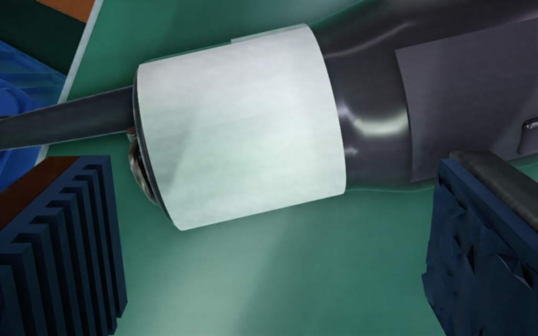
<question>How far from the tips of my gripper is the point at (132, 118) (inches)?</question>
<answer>Distance is 2.2in.</answer>
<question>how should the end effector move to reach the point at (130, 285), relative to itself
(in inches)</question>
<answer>1.5in to the left, 1.7in down and 2.2in forward to get there.</answer>
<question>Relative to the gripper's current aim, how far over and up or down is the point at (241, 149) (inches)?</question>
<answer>Correction is 0.2in to the left and 0.3in up.</answer>
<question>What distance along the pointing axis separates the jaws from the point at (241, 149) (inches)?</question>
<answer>0.7in or so.</answer>
